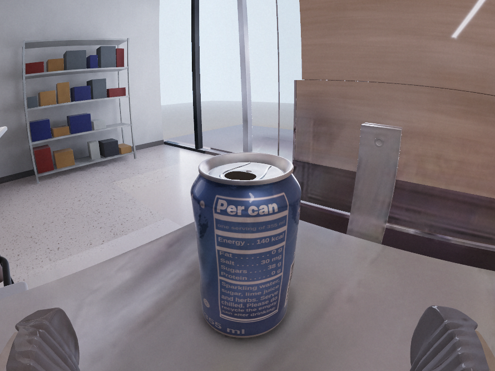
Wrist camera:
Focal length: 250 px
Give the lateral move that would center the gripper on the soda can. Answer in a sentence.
To be in line with the soda can, the fingertips should slide 0.011 metres to the right.
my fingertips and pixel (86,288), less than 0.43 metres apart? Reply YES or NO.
YES
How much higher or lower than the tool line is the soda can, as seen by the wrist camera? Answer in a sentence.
In the end effector frame, the vertical misalignment between the approach axis and the soda can is 0.018 metres up.
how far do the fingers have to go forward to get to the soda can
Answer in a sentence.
In the gripper's forward direction, the gap from the tips to the soda can measures 0.047 metres.
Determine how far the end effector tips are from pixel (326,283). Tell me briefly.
Distance from the fingertips to pixel (326,283): 0.150 metres.
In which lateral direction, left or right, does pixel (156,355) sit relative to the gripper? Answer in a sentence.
From the hand's current position, pixel (156,355) is to the left.
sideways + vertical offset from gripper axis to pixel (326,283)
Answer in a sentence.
Move the gripper 0.078 metres to the right and 0.074 metres down.
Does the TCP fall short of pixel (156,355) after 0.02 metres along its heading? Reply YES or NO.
YES
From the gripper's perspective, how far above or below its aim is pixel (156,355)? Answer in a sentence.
Seen from the wrist camera, pixel (156,355) sits off the gripper axis vertically, at 0.082 metres down.
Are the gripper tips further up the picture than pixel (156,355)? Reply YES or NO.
YES.
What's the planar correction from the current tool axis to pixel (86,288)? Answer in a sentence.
Move the gripper 0.139 metres to the left and 0.079 metres down.
